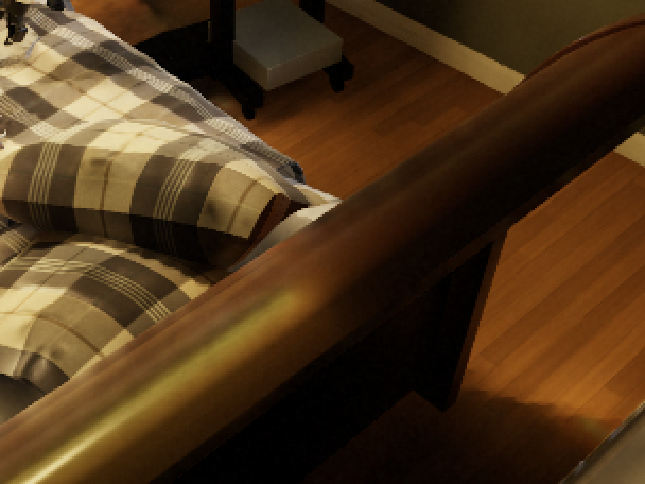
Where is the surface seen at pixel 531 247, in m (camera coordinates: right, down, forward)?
(0.613, 0.016, 3.237)

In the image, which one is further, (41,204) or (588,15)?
(588,15)

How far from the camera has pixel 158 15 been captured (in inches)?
160.17

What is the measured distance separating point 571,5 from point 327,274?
2.435m

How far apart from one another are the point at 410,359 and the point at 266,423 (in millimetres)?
520

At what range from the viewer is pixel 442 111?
3707 mm

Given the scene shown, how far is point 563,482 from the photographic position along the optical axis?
2.521 metres

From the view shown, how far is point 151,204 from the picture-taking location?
1.977 metres

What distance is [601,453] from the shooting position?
2603 millimetres

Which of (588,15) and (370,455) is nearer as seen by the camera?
(370,455)

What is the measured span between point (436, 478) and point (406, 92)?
1601 millimetres

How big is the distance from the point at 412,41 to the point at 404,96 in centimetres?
32.5

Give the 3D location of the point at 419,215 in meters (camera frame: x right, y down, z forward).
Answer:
(0.121, -0.034, 1.364)

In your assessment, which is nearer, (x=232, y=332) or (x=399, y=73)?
(x=232, y=332)

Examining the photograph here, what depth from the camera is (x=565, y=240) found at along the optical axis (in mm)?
3267

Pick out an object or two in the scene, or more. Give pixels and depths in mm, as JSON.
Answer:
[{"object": "plaid pillow", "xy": [115, 189], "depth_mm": 2015}]

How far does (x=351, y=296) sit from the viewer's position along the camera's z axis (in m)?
1.261

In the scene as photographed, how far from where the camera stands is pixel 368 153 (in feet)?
11.534
